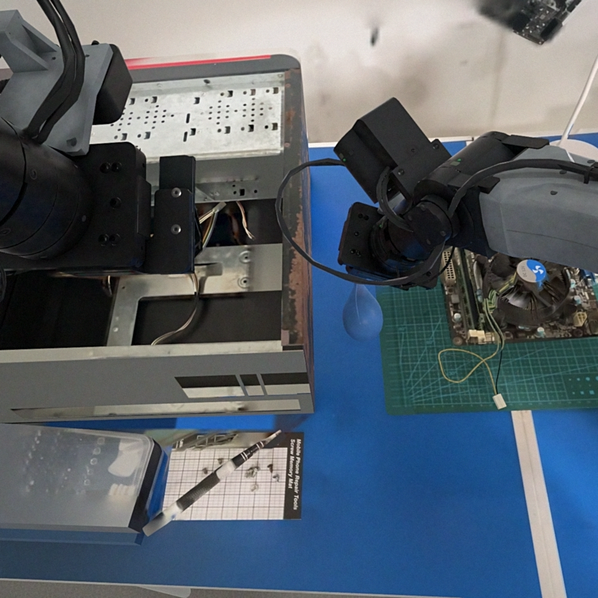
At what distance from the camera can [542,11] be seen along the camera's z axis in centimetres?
86.8

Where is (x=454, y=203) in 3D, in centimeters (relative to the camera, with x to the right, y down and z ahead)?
(10.2, -6.3, 36.1)

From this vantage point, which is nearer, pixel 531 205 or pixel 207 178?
pixel 531 205

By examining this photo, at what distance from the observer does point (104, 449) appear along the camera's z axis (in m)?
0.56

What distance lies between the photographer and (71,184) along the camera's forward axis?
10.42 inches

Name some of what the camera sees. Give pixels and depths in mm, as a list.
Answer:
- clear parts box (117,537): 549 mm
- blue teardrop-shaped bulb (362,320): 601 mm
- precision screwdriver (189,497): 564 mm

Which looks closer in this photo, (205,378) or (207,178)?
(205,378)

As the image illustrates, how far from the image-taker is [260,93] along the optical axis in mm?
647

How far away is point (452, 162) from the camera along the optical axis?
0.38 meters

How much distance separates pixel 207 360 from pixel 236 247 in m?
0.27

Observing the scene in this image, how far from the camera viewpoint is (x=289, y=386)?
61.7 centimetres

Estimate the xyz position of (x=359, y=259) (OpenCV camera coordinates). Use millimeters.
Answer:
(60, -38, 536)

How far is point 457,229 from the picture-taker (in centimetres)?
37.7

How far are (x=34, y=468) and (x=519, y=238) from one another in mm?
511

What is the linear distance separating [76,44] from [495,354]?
1.685 ft

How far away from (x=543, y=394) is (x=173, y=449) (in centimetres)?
40.7

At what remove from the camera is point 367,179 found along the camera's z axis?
454mm

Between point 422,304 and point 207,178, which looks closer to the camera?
point 422,304
